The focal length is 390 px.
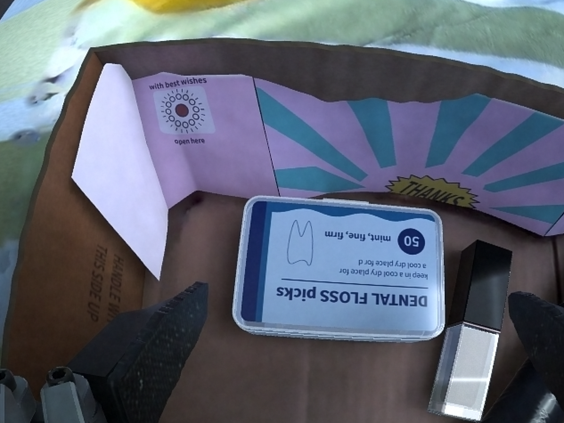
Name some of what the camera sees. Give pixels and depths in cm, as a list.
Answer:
- lip gloss [481, 308]: 15.5 cm

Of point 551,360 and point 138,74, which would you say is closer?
point 551,360

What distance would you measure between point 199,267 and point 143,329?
0.105m

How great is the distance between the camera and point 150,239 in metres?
0.163

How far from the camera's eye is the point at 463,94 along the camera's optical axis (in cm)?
13.3

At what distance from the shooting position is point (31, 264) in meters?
0.101

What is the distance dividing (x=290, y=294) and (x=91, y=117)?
100mm

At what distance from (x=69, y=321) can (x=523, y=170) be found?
0.197m

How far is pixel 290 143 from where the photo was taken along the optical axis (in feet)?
0.551

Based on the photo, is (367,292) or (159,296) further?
(159,296)

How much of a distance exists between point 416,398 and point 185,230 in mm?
138

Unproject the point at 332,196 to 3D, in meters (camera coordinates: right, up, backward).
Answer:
(0.026, 0.008, -0.199)

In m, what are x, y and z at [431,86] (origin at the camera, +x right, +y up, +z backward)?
(0.053, 0.047, -0.132)

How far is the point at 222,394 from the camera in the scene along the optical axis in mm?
163

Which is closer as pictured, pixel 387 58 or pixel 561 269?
pixel 387 58

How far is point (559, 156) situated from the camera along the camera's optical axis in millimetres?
142

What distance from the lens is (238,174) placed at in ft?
0.608

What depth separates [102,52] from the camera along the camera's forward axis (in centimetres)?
12.9
